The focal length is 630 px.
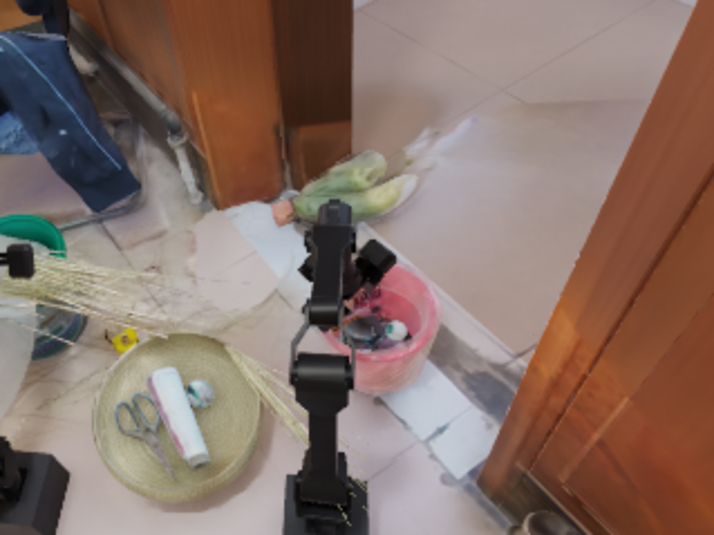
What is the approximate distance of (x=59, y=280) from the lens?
3.933ft

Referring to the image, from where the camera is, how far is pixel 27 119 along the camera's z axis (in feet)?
3.97

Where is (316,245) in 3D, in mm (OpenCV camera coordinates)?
(-63, -34, 984)

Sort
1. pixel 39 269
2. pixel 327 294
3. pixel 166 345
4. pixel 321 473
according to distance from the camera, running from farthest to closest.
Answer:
pixel 166 345, pixel 39 269, pixel 321 473, pixel 327 294

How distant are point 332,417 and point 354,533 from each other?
0.31 m

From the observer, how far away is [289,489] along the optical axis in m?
1.13

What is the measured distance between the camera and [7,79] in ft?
3.75

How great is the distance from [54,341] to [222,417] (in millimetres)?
445

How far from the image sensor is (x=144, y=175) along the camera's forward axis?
1.74 m

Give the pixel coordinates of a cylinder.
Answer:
(166, 395)

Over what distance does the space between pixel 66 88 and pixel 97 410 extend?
676 millimetres

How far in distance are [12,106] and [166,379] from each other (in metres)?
0.67

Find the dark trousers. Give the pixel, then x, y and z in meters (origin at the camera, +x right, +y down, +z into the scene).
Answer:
[79,135], at (-0.573, -0.282, 1.235)

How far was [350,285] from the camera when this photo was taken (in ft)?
3.70

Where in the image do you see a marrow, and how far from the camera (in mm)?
(357, 164), 1643 mm

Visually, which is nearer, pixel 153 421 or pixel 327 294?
pixel 327 294

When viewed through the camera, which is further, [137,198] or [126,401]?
[137,198]

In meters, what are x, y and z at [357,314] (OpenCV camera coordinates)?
(-0.007, 0.102, 1.431)

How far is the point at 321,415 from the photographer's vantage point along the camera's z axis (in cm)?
88.6

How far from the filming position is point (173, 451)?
1.26 m
